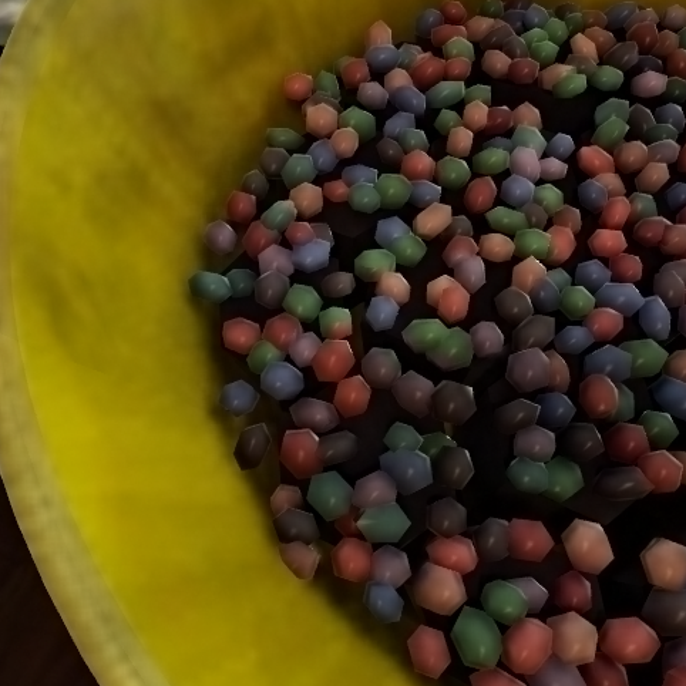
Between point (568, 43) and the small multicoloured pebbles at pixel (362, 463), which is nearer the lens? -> the small multicoloured pebbles at pixel (362, 463)
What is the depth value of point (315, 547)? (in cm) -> 9.7 centimeters
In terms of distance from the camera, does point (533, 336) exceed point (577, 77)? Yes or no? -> no
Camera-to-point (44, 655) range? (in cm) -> 10.3 centimeters
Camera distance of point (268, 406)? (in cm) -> 11.6 centimeters
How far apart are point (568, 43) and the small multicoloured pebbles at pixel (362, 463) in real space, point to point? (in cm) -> 10.0 centimeters
